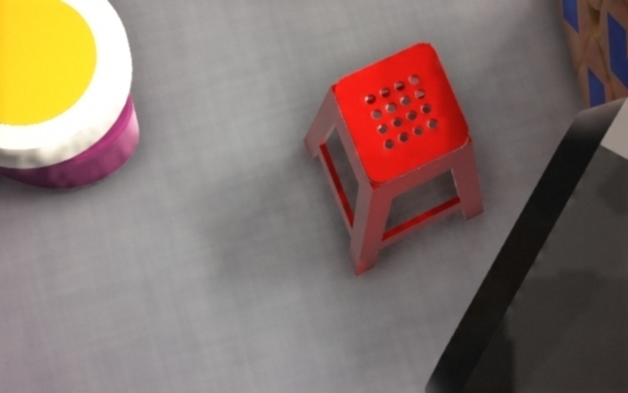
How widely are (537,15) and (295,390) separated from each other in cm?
11.6

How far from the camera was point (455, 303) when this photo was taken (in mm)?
403

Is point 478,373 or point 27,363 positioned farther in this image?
point 27,363

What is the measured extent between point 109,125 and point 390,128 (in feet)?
0.223

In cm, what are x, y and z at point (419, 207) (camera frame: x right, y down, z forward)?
(2.6, 0.3, 41.2)

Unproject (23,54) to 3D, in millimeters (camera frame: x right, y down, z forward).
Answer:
(-68, -33, 395)

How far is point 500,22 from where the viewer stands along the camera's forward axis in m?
0.430

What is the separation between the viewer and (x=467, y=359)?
0.851ft

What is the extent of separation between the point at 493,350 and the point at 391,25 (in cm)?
18.5

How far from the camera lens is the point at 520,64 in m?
0.426

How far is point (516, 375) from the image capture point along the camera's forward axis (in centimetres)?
25.7

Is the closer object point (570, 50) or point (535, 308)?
point (535, 308)

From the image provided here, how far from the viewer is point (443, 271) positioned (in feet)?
1.332

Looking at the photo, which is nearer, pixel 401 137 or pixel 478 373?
pixel 478 373

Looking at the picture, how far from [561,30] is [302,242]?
0.087 meters

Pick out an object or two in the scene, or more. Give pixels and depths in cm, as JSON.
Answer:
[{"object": "red toy stool", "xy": [427, 157], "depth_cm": 37.3}]

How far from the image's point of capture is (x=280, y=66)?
0.425 metres

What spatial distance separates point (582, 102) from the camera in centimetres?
42.2
